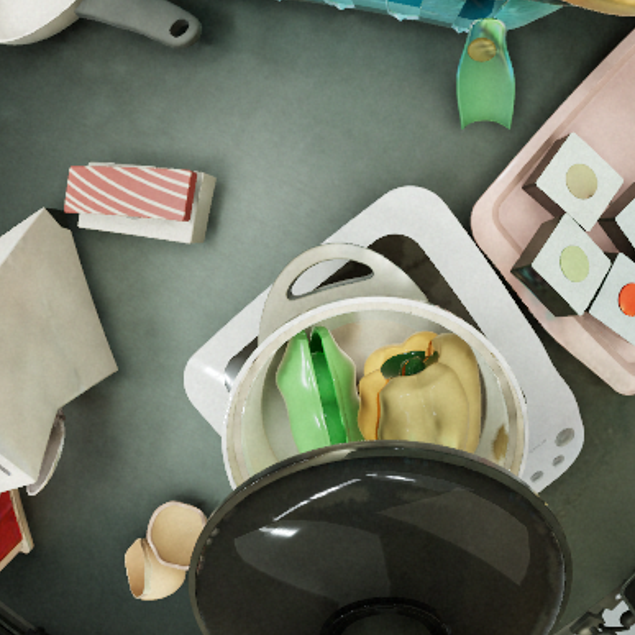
Find the depth of the white knife block at (x=31, y=279).
Options: 20 centimeters | 35 centimeters
=> 20 centimeters
Please tell me whether the surface at (x=220, y=243) or the dark pot lid at (x=440, y=542) is farther from the camera.
Options: the dark pot lid at (x=440, y=542) | the surface at (x=220, y=243)
=> the surface at (x=220, y=243)
Which is the more faraway one, the eggshell at (x=137, y=561) or the surface at (x=630, y=38)?
Options: the eggshell at (x=137, y=561) | the surface at (x=630, y=38)
=> the eggshell at (x=137, y=561)
